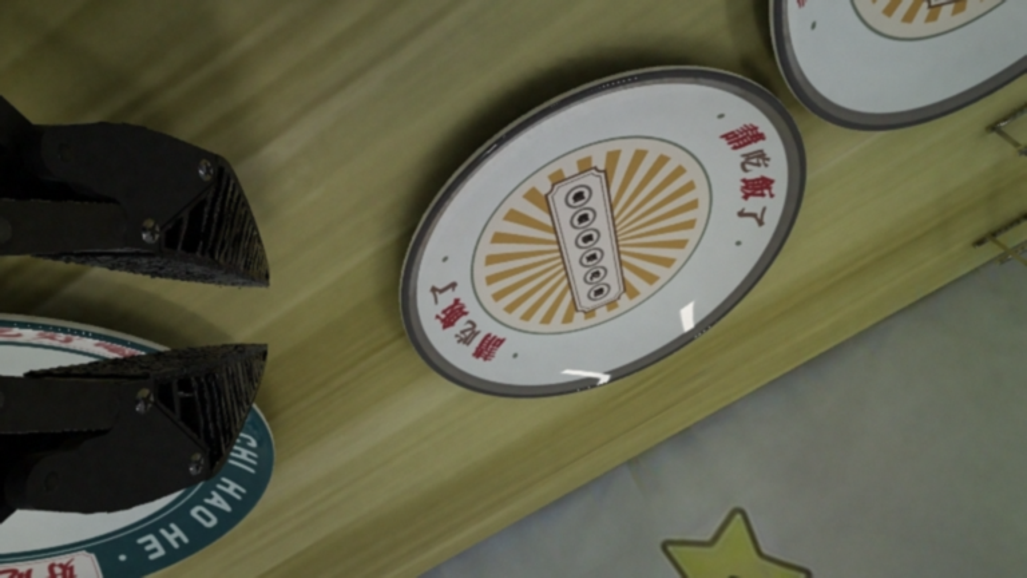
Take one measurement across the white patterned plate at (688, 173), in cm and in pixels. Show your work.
Physical size ≈ 17.4 cm
Opposite edges: (413, 345), (792, 117)
Size in pixels = √((792 - 413)² + (345 - 117)²) = 442 px
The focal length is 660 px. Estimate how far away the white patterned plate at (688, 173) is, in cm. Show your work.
Distance = focal length × physical size / size in pixels = 660 × 17.4 / 442 = 26.0 cm
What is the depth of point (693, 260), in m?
0.32
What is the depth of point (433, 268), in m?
0.26
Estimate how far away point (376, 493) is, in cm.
38.8
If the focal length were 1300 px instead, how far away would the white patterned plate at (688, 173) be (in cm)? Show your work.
Distance = focal length × physical size / size in pixels = 1300 × 17.4 / 442 = 51.2 cm
